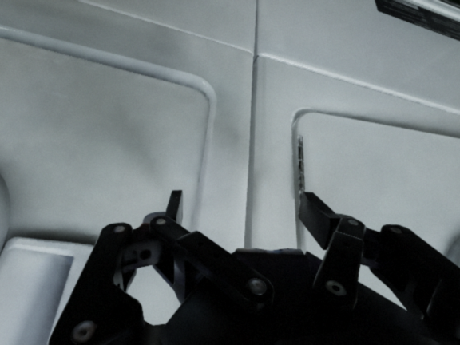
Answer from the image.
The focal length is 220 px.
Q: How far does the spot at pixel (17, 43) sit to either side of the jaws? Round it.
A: Centering the tool tip on the spot at pixel (17, 43) calls for a sideways translation of 19 centimetres left.
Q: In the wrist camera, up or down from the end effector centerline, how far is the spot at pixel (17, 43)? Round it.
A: For the arm to point straight at the spot at pixel (17, 43), its up/down shift in the gripper's own frame is 11 centimetres up.
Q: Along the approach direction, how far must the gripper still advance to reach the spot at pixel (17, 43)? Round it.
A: The forward offset of the spot at pixel (17, 43) from the gripper's fingertips along the gripper's pointing direction is 8 centimetres.
